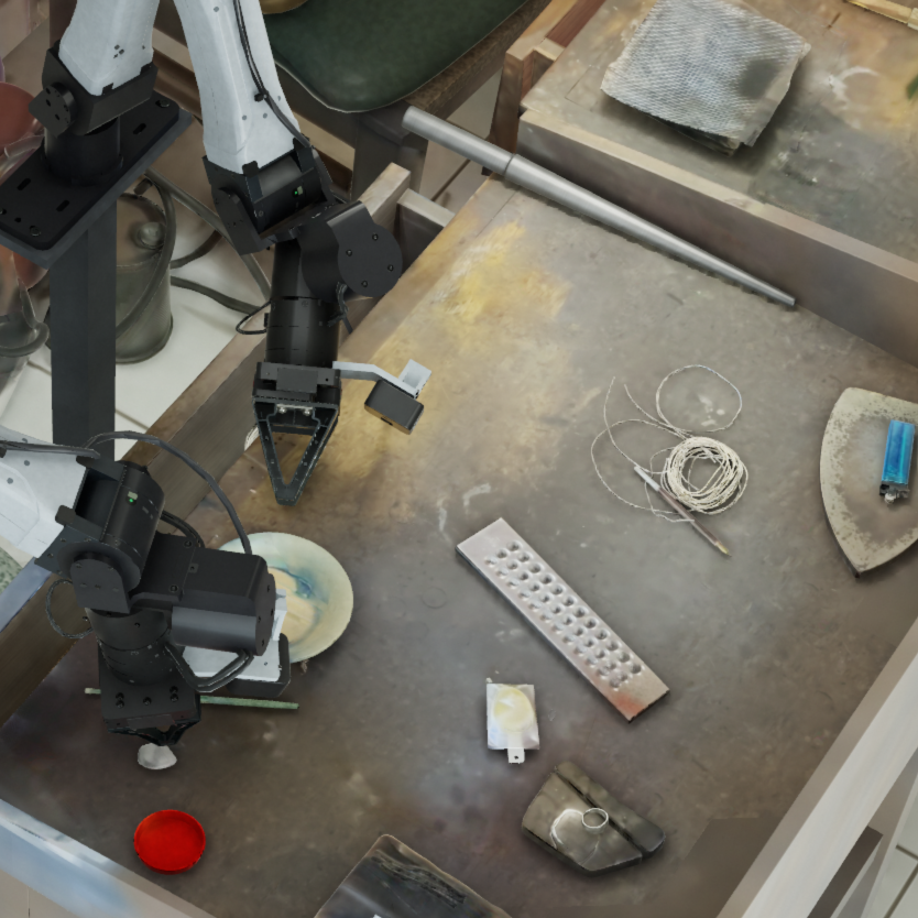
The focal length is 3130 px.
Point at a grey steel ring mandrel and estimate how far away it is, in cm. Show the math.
Location: (640, 227)
Endpoints: (403, 116), (796, 298)
Apparent size = √((796 − 403)² + (298 − 116)²) = 433 px
Actual size ≈ 37.6 cm
Distance = focal length × actual size ÷ apparent size = 3130 × 37.6 ÷ 433 = 271.8 cm
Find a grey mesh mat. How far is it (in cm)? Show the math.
Location: (751, 59)
Endpoints: (635, 32), (785, 94)
Apparent size = √((785 − 635)² + (94 − 32)²) = 162 px
Actual size ≈ 14.5 cm
Distance = focal length × actual size ÷ apparent size = 3130 × 14.5 ÷ 162 = 280.2 cm
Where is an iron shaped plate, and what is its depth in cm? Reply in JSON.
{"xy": [892, 532], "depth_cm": 251.5}
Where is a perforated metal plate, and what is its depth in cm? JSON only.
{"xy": [503, 569], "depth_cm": 245.4}
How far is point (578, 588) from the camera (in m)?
2.459
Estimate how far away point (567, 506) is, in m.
2.504
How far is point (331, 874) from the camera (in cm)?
228.2
